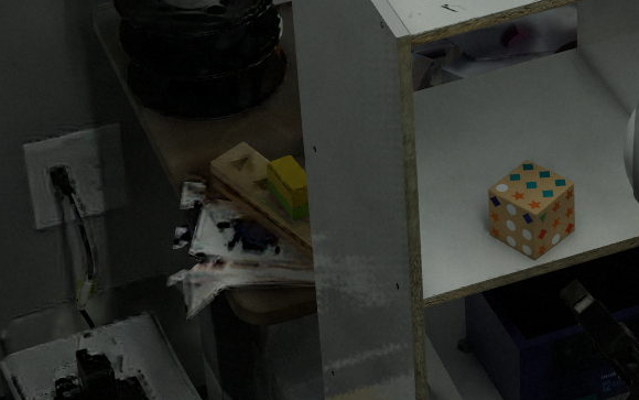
Question: Could you estimate how far pixel (x=483, y=333) is from the camera?
Answer: It's roughly 2.74 metres from the lens.

Question: Distance from camera to pixel (x=281, y=107) minus distance to the multicolour puzzle cube seen at (x=548, y=219): what is it?
Answer: 0.84 metres behind.

Question: When you look at this photo, can you tell me which of the two, pixel (x=263, y=215) or pixel (x=397, y=54), is positioned farther away from the camera that took it?
Answer: Pixel (x=263, y=215) sits farther back.

Question: i need the depth for pixel (x=280, y=174)
Answer: Somewhere near 3.12 metres.

Question: For this image, is the camera closer to pixel (x=554, y=399) or not, when compared with pixel (x=175, y=213)? Reply YES or NO.
Answer: YES.

Question: Based on this photo, what's the distance between pixel (x=281, y=107) and the multicolour puzzle cube seen at (x=548, y=219)?
Answer: About 0.89 metres apart.

Question: Please give distance of pixel (x=263, y=215) from pixel (x=175, y=213).
Answer: It comes to 0.66 metres.

